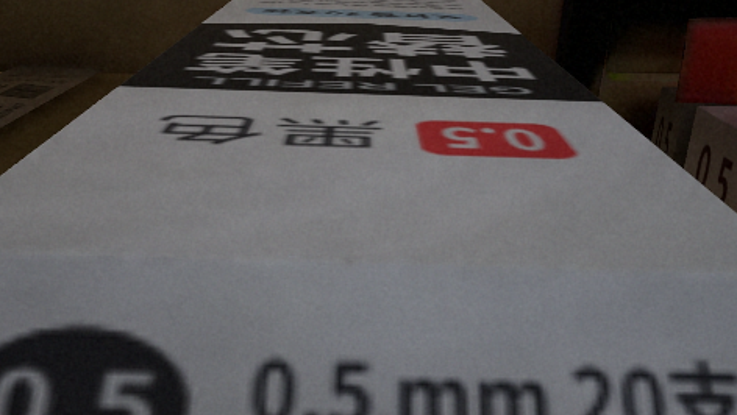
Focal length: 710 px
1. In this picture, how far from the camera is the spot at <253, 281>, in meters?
0.042 meters
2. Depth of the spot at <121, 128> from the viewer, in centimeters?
6.5 centimeters
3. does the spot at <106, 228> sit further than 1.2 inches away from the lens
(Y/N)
Y
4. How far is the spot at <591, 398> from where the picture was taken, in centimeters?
4.0 centimeters
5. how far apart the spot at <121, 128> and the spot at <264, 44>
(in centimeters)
4.4 centimeters
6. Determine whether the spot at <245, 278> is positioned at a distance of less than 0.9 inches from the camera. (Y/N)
N
